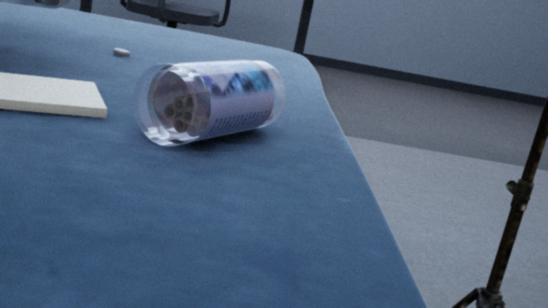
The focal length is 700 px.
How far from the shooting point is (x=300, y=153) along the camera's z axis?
1.604ft

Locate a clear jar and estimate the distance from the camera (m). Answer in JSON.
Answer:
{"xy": [235, 94], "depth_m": 0.458}

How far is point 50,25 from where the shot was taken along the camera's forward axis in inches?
32.05

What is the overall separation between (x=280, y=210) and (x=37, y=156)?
136mm

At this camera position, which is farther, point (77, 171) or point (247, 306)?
point (77, 171)

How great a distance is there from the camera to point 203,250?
1.014 feet

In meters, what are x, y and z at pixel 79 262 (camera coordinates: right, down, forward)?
(-0.077, 0.043, 0.277)

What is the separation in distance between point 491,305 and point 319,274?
98.2 cm

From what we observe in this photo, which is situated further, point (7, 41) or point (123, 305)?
point (7, 41)

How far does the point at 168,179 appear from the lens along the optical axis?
1.273ft

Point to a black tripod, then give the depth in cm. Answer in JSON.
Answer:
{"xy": [510, 231], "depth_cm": 117.3}

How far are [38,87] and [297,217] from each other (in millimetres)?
234

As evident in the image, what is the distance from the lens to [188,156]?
0.43 metres

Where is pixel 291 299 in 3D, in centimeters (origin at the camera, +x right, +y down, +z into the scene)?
(0.7, 5.8, 28.1)

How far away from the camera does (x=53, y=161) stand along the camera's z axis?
0.38m

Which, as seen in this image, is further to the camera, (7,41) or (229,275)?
(7,41)

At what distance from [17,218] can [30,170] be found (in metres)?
0.06

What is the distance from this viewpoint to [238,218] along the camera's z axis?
0.35 meters

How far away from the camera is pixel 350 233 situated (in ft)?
1.19
